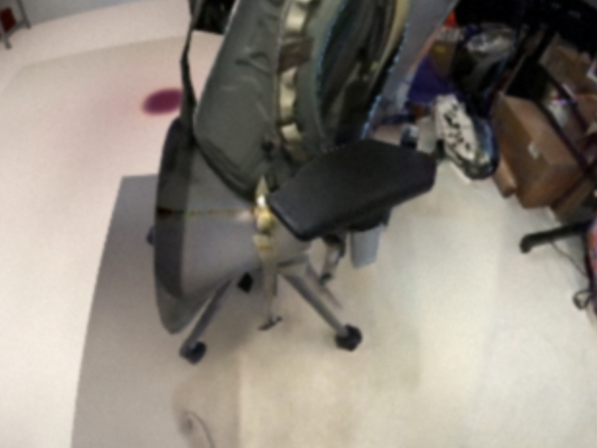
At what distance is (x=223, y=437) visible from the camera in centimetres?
81.9

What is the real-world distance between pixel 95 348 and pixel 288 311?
0.578 metres

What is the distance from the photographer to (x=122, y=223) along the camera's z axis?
1.193 m

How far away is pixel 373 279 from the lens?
1114mm

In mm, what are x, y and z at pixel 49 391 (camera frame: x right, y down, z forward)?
(-703, 494, 826)

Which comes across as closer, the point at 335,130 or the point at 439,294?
the point at 335,130

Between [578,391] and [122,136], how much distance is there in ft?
6.568

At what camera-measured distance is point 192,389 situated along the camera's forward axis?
2.914 ft

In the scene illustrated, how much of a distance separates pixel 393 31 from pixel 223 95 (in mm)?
319

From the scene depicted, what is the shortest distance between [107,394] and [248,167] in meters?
0.742

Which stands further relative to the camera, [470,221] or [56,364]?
[470,221]

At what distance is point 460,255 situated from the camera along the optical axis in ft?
3.850

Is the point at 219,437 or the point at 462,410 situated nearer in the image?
the point at 219,437

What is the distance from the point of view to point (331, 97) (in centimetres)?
51.8

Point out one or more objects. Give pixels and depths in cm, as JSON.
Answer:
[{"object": "rucksack", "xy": [331, 45], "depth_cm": 45.7}]

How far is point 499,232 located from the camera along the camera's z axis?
4.058 feet

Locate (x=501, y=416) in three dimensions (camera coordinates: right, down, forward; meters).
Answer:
(0.591, 0.540, 0.859)

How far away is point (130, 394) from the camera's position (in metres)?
0.859
